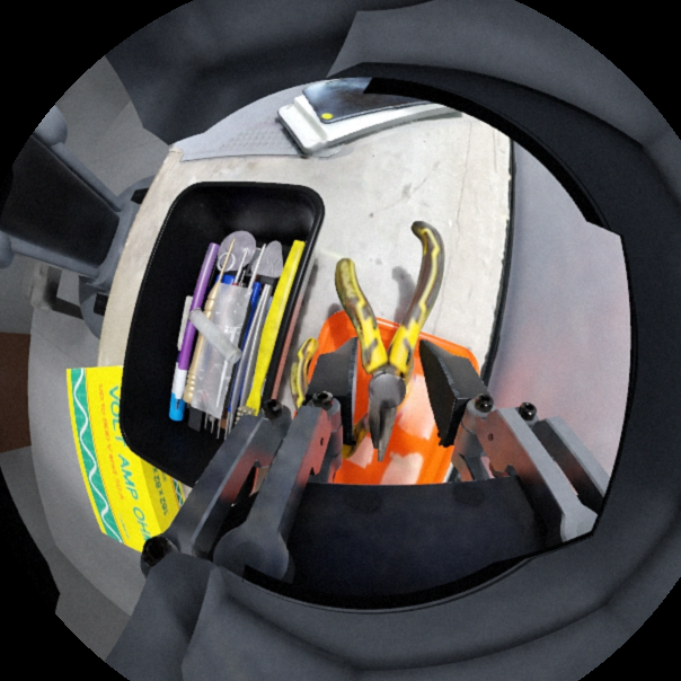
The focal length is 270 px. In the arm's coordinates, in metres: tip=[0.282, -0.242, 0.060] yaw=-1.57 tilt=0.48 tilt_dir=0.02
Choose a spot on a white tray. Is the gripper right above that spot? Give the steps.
White tray: pixel (316, 141)
Where the gripper would land: (382, 347)
Error right in the image ≈ -0.056 m
Error up in the image ≈ 0.180 m
Image right, in the arm's axes = (cos(yaw), sin(yaw)) = (cos(-1.57), sin(-1.57)) = (0.001, -1.000)
Image up, in the arm's axes = (-sin(yaw), cos(yaw)) = (1.000, 0.001)
Move = error right · image right + error up · image up = -0.056 · (0.001, -1.000) + 0.180 · (1.000, 0.001) = (0.180, 0.056) m
Target = tip + move = (0.282, -0.242) + (0.180, 0.056) = (0.462, -0.186) m
Length of the move = √(0.180² + 0.056²) = 0.189 m
Lined up (within 0.02 m)? 0.189 ≥ 0.02, so no
